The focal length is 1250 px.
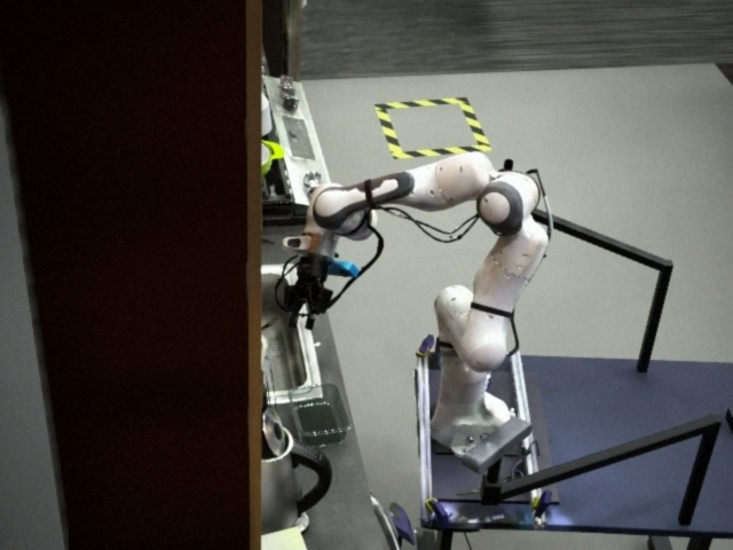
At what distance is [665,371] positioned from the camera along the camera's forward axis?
3365mm

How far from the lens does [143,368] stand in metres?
1.755

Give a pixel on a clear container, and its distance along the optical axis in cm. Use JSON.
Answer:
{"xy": [310, 401], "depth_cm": 305.8}

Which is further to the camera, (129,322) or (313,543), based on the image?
(313,543)

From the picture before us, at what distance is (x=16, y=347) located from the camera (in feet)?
5.511

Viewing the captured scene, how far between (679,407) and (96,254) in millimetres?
2041

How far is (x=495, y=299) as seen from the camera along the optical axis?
282.2 cm

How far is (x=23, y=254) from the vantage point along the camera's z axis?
63.30 inches

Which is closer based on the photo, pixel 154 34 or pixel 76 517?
pixel 154 34

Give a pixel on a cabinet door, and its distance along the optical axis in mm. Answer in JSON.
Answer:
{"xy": [252, 264], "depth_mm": 1677}

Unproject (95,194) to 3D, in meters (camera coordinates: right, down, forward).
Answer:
(-0.340, -0.101, 1.565)

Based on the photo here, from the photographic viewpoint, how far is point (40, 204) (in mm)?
1560

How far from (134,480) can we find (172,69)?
2.294 feet

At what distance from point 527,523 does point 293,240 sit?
86.3cm

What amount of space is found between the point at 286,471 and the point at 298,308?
1.700 feet

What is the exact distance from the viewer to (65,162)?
1.530 metres

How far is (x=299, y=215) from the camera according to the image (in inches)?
143.29

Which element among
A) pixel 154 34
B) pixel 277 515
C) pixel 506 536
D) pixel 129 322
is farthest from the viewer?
pixel 506 536

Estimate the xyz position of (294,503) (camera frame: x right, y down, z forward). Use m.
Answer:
(-0.155, 0.495, 2.705)

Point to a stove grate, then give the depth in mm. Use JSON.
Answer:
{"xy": [285, 195], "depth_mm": 3608}
